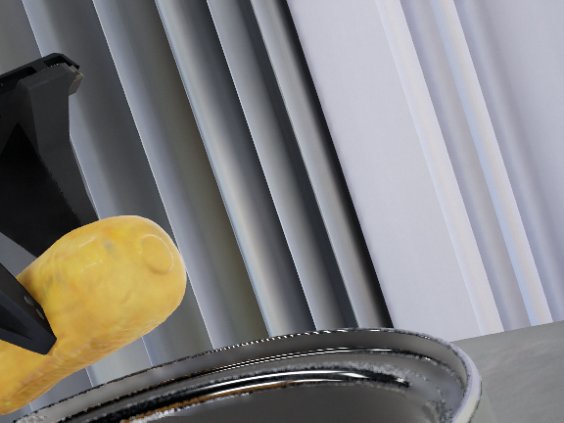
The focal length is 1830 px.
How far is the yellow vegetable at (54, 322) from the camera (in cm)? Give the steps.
Physical size ~ 3.8 cm
Opposite edges: (23, 269), (82, 369)
Apparent size = sqrt((82 - 23)**2 + (369 - 269)**2) = 116 px
Distance from the camera = focal length * physical size / apparent size = 1830 * 3.8 / 116 = 59.9 cm
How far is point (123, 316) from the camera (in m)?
0.56
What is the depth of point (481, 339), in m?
1.08
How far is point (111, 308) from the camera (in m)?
0.56
